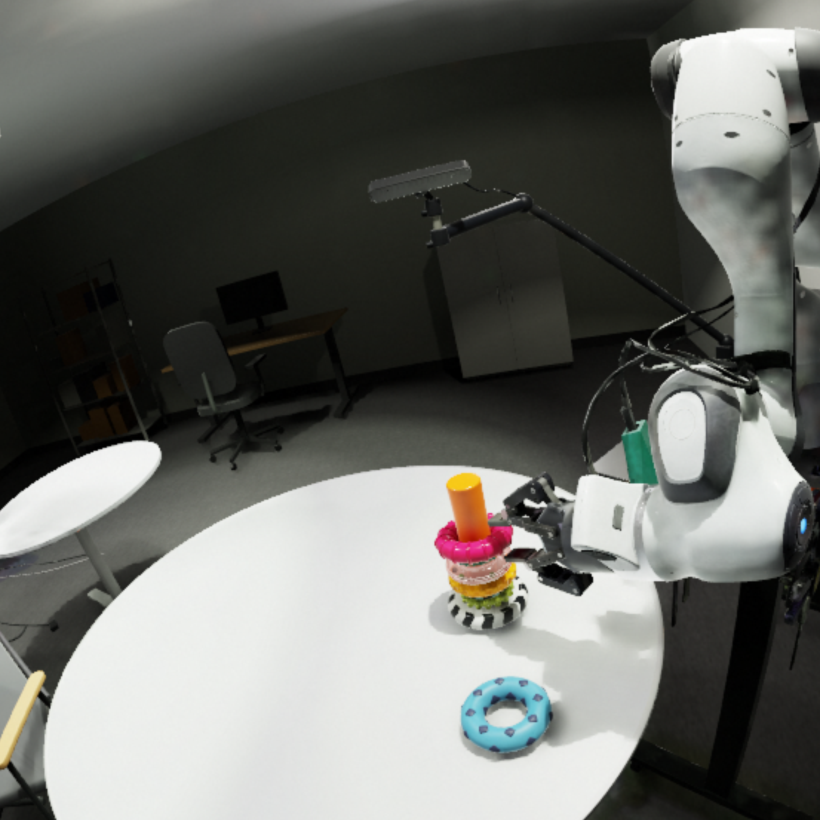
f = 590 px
Q: Is the blue ring at (504, 737) more than 6.4 inches wide, edge to edge? Answer yes or no.
A: No.
Q: Estimate the distance from the camera to the blue ring at (504, 737). Answer in a sentence.
A: The depth at the blue ring at (504, 737) is 21.4 inches.
